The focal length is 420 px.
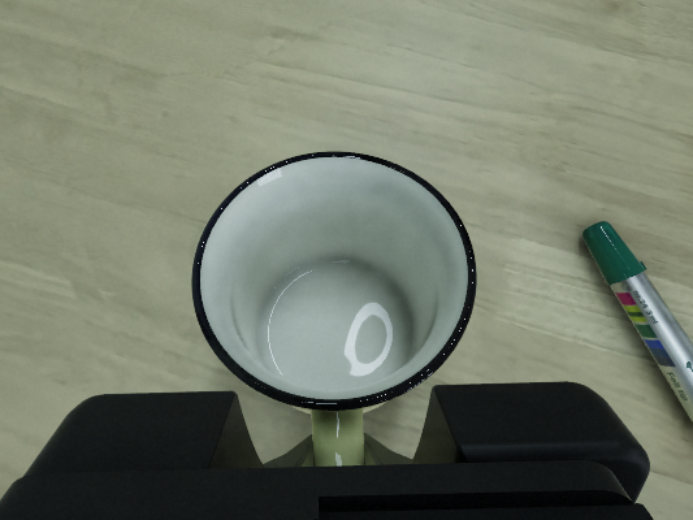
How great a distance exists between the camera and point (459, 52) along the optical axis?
0.282 metres

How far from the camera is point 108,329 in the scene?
8.60 inches

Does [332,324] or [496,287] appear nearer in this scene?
[332,324]

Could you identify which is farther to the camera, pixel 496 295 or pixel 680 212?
pixel 680 212

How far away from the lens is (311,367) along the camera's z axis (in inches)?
7.84

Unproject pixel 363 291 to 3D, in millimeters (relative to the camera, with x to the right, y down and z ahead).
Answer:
(9, 17, 217)

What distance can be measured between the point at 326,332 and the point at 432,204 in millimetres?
86

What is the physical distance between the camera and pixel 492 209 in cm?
24.9

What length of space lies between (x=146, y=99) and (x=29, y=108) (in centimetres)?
7.3

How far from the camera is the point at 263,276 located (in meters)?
0.200

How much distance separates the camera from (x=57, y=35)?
273mm

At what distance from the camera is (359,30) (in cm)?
28.4

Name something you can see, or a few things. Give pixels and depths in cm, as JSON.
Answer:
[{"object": "mug", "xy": [304, 250], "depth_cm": 21.2}, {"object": "marker pen", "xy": [683, 377], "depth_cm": 21.0}]

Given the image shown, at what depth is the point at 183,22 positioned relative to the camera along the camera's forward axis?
0.280 m

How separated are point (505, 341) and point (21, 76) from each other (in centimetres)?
34.1

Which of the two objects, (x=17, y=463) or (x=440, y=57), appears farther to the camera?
(x=440, y=57)

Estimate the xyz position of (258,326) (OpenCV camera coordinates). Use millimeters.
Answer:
(-44, 33, 204)

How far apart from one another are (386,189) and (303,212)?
0.040 meters
